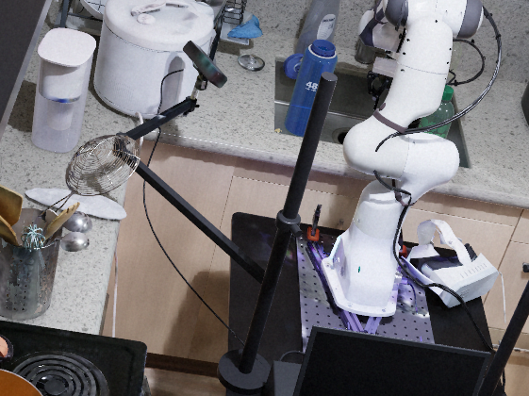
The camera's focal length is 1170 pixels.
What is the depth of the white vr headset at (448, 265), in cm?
283.0
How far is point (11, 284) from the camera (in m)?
2.15
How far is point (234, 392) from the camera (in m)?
2.33
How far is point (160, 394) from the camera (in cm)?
328.2
